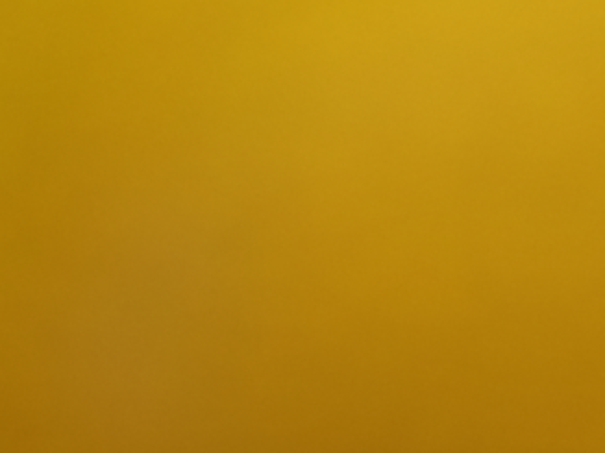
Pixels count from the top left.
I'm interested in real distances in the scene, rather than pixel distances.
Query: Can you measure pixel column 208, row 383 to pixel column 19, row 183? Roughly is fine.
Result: 0.01 meters
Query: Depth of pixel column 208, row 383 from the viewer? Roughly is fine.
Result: 0.03 meters
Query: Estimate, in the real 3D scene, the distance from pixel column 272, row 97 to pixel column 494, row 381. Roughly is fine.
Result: 0.01 meters
